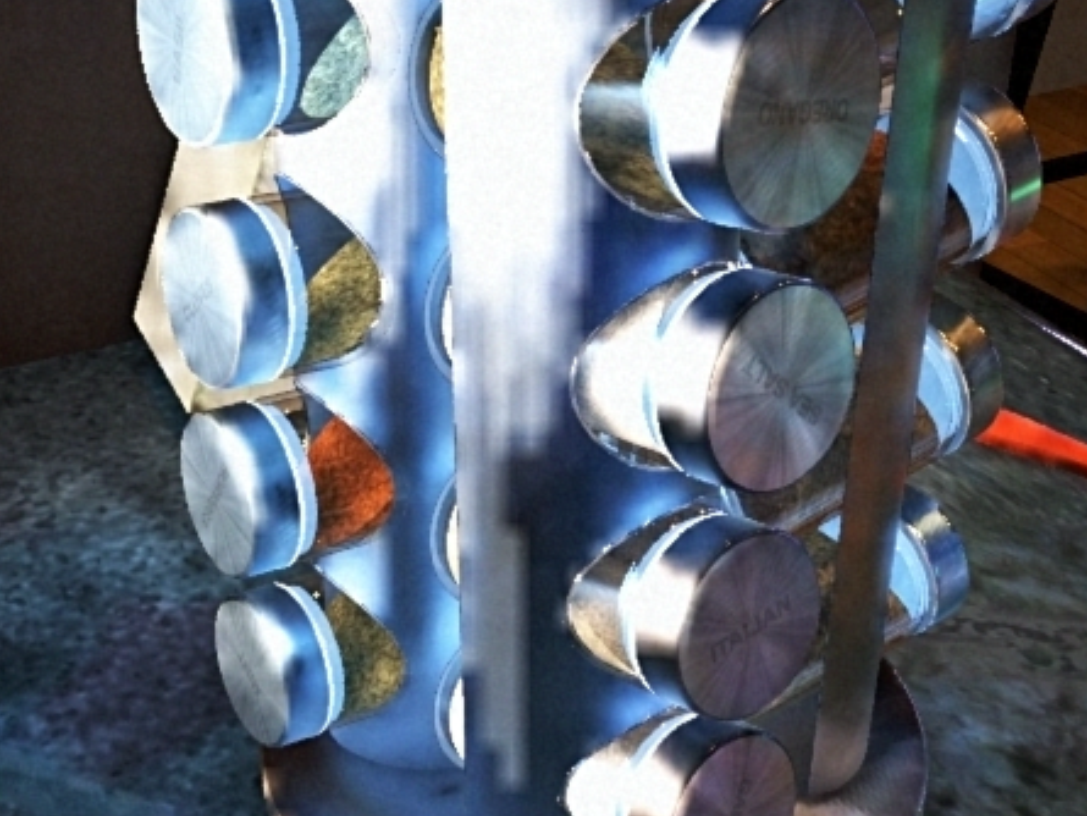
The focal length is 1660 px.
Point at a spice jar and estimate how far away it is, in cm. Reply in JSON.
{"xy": [702, 72], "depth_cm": 28.5}
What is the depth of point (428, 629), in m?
0.45
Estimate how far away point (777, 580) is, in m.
0.36
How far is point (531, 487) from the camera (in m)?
0.36
